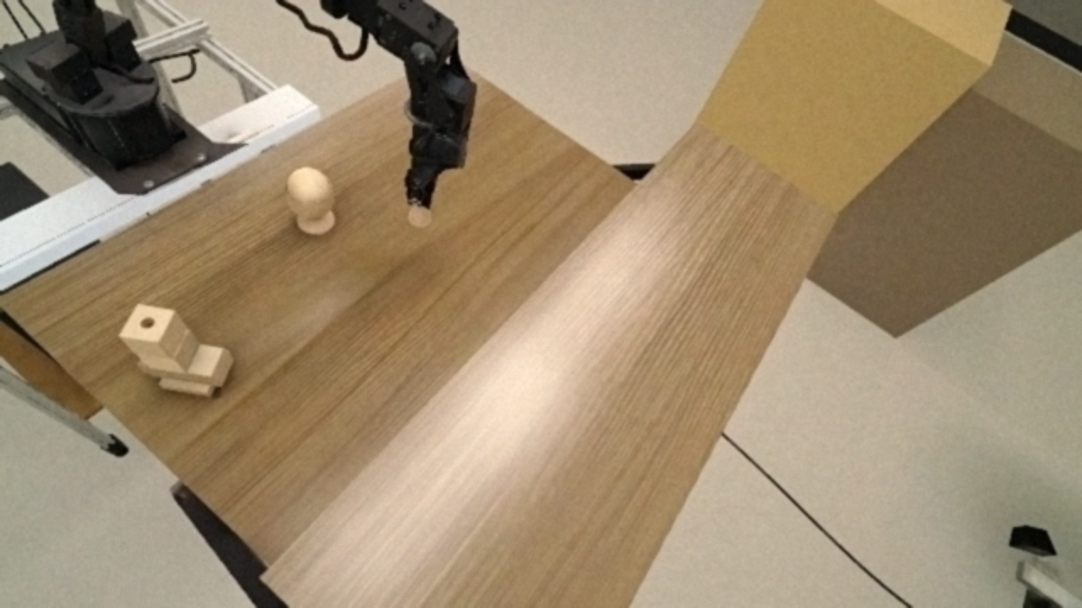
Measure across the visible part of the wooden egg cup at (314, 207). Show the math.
Physical size: about 4.1 cm
Opposite edges: (292, 210), (332, 205)
Size in the image = sqrt((332 - 292)^2 + (210 - 205)^2) = 40 px
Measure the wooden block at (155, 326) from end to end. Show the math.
Physical size: about 4.2 cm
Opposite edges: (141, 354), (164, 309)
Size in the image = sqrt((164 - 141)^2 + (354 - 309)^2) = 51 px
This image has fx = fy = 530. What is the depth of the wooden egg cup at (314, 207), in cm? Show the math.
Depth = focal length * physical size / size in the image = 530 * 4.1 / 40 = 54.3 cm
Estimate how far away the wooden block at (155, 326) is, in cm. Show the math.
Depth = focal length * physical size / size in the image = 530 * 4.2 / 51 = 43.6 cm
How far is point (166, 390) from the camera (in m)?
0.492
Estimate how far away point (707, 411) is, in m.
0.450
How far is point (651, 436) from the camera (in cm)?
42.8
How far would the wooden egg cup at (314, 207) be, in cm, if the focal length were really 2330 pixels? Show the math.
Depth = focal length * physical size / size in the image = 2330 * 4.1 / 40 = 238.8 cm
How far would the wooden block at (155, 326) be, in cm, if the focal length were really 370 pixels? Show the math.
Depth = focal length * physical size / size in the image = 370 * 4.2 / 51 = 30.5 cm
